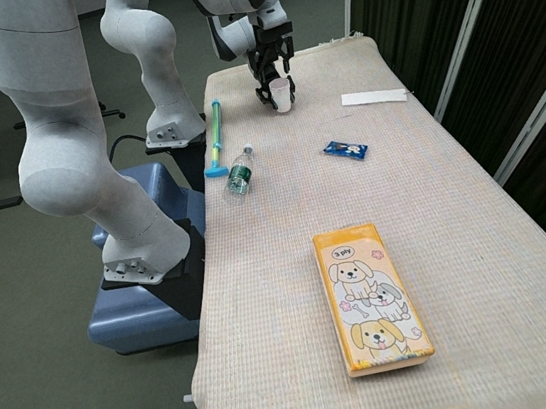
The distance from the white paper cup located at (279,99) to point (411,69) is 95.4 centimetres.
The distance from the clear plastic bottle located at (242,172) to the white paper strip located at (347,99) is 48.9 centimetres.
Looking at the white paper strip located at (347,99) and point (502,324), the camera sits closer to point (502,324).
